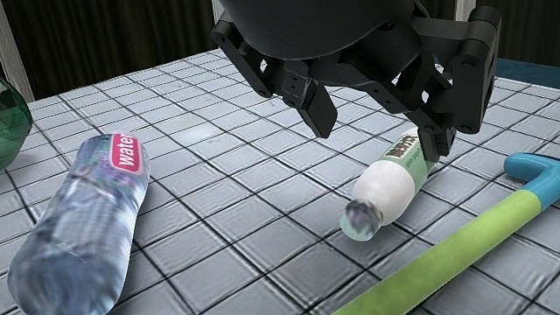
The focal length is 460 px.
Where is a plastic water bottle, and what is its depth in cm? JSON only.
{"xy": [86, 239], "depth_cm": 24.3}
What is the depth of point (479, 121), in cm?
20.4
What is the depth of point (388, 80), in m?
0.21
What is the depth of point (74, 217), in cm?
25.8
